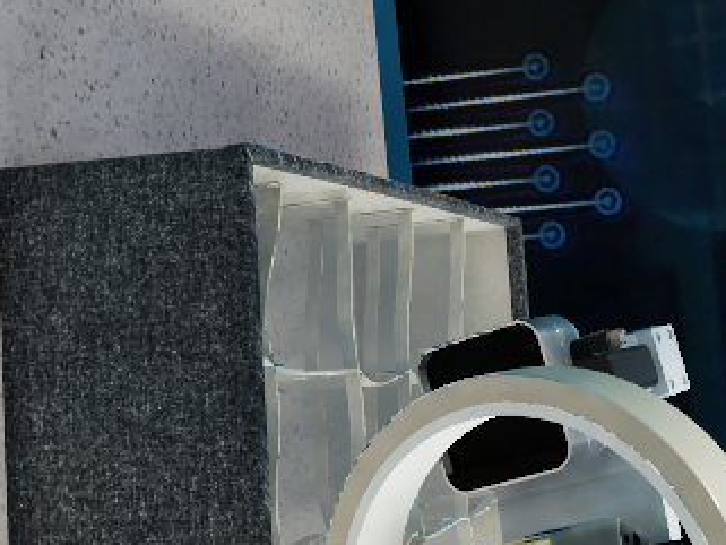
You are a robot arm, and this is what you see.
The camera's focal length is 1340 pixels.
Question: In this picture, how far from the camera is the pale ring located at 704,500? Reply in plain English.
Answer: Depth: 23.3 centimetres.

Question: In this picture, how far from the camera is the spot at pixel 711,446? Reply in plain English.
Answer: Depth: 24.7 centimetres.

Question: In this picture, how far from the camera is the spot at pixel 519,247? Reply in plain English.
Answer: Depth: 74.6 centimetres.

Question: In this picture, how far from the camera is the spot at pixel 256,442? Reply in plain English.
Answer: Depth: 45.8 centimetres.

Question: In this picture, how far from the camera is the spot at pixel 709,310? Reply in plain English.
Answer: Depth: 82.3 centimetres.

